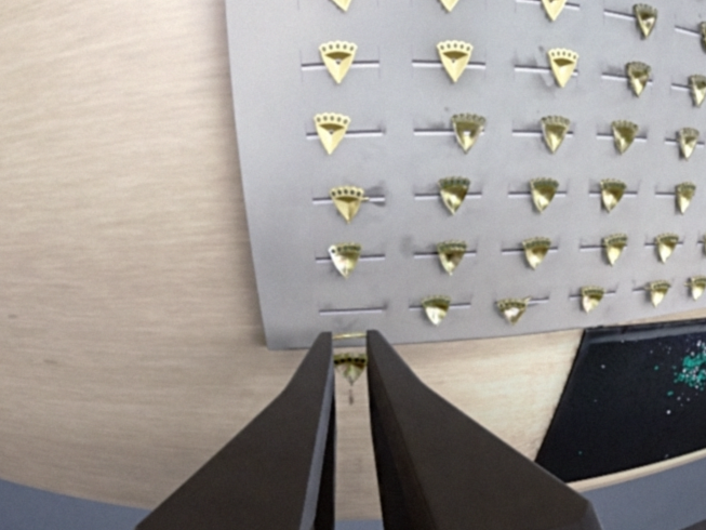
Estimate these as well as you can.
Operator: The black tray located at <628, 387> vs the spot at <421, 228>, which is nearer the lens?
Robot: The spot at <421, 228>.
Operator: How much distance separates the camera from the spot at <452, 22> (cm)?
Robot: 10.0 cm.
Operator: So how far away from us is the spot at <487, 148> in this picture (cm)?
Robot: 11.6 cm.
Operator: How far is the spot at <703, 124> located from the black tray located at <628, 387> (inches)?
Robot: 4.9 in.
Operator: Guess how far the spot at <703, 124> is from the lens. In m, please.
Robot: 0.112 m.
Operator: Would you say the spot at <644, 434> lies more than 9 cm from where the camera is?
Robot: Yes.
